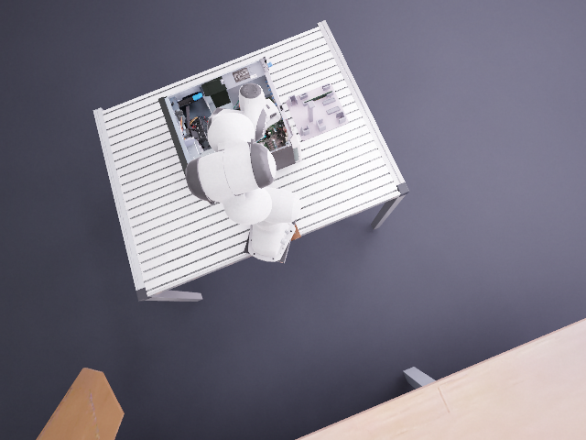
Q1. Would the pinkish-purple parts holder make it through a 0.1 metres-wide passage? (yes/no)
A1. No

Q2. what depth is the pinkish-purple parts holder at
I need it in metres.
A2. Estimated at 1.70 metres.

